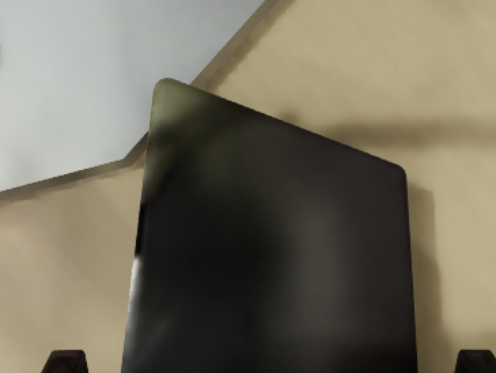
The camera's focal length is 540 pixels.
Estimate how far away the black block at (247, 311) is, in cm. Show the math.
Actual size: about 7.3 cm
Opposite edges: (128, 311), (414, 311)
Size in pixels = 414 - 128 = 286 px
Depth = focal length * actual size / size in pixels = 540 * 7.3 / 286 = 13.8 cm
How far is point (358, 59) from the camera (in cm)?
19.0
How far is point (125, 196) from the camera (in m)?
0.186
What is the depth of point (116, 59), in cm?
17.8
